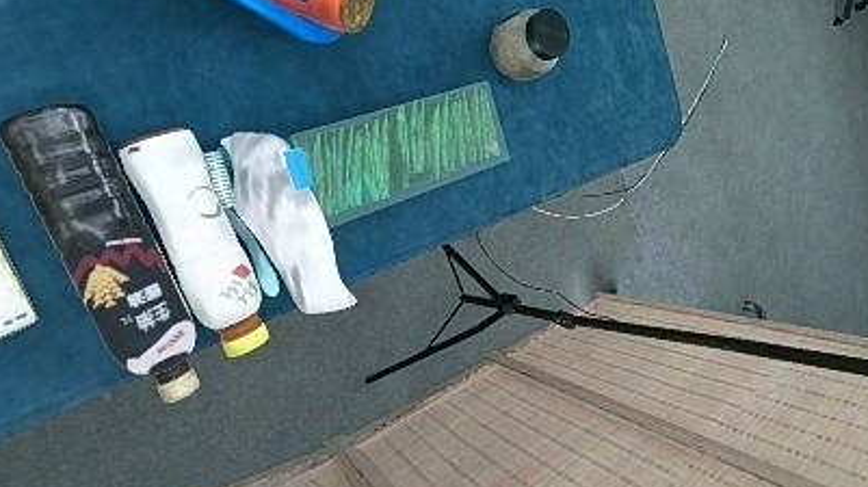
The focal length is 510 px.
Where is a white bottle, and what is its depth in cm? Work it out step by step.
Location: (206, 254)
Edges: (150, 134), (246, 334)
Apparent span = sqrt((246 - 150)^2 + (334 - 134)^2) = 222 px
True span ≈ 20.6 cm
Depth = focal length * true span / apparent span = 510 * 20.6 / 222 = 47.3 cm
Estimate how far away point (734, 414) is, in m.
1.052
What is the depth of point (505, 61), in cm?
70.4
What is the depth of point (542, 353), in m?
1.542
